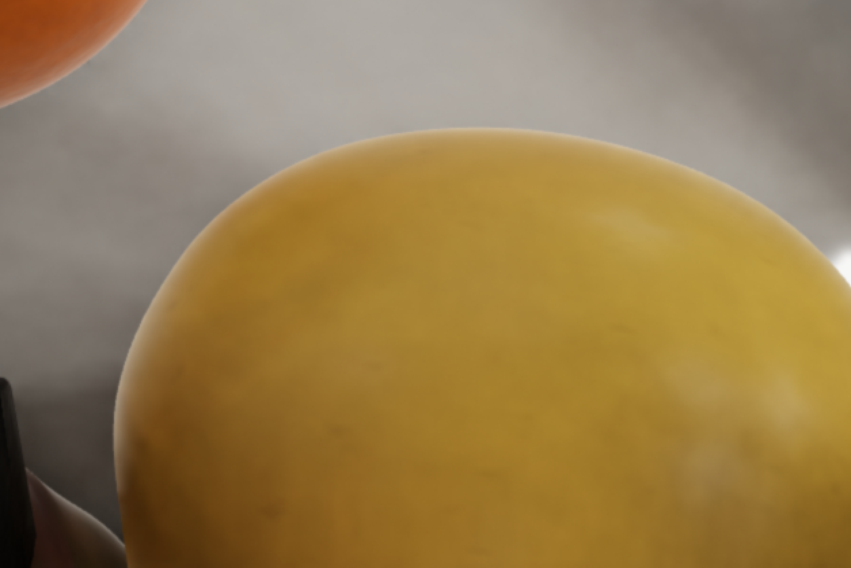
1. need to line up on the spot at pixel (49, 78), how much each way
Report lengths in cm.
left: 4.8 cm, then up: 2.6 cm
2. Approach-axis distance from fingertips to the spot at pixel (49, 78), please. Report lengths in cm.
3.1 cm
